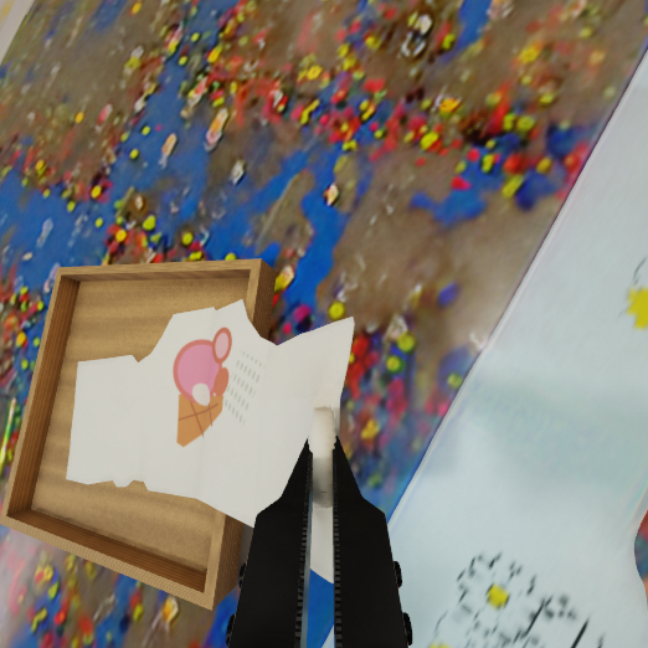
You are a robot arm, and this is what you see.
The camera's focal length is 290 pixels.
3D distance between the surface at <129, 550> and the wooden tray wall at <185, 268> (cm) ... 22.7
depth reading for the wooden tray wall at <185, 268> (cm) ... 24.3
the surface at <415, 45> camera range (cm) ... 25.7
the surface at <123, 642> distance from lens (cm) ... 20.3
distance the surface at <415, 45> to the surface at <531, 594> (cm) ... 39.0
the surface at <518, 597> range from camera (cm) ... 14.1
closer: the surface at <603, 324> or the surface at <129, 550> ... surface at <603, 324>
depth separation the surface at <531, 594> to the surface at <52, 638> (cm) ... 8.4
